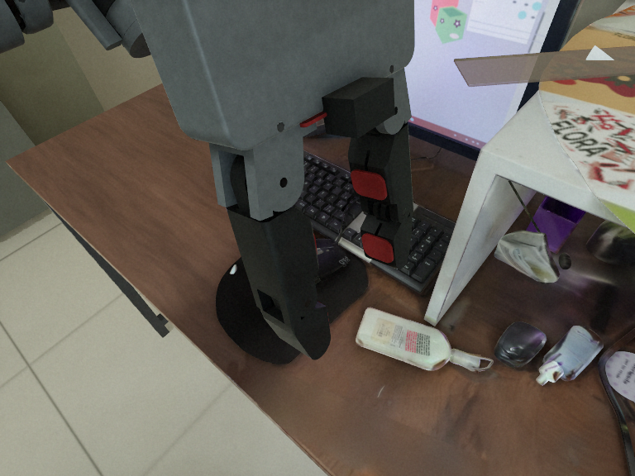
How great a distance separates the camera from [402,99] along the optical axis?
28.1 cm

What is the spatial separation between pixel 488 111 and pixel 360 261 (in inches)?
10.44

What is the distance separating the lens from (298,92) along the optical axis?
200 mm

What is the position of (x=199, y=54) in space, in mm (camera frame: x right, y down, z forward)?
(-49, -77, 155)

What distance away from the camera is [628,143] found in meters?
0.265

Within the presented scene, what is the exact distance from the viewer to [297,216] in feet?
0.756

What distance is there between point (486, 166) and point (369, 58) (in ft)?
0.393

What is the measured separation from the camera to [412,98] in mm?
560

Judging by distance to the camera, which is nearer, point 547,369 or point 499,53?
point 547,369

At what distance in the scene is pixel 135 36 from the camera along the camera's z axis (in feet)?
1.021

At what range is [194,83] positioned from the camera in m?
0.169

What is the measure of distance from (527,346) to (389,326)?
0.155 m

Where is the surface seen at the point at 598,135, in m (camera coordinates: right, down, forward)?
(0.206, -0.075, 0.272)

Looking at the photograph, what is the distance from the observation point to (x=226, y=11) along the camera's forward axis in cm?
15.7

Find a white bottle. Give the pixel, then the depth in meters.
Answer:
(385, 333), 0.439 meters

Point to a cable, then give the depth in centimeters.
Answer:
[629,453], 36.2 centimeters

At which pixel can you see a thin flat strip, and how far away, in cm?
(574, 60), 34.1 cm

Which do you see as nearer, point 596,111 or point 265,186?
point 265,186

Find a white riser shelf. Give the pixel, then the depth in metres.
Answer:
[503, 161], 0.267 metres

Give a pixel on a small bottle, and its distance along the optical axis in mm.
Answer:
[570, 355], 406 mm

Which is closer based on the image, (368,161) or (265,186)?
(265,186)
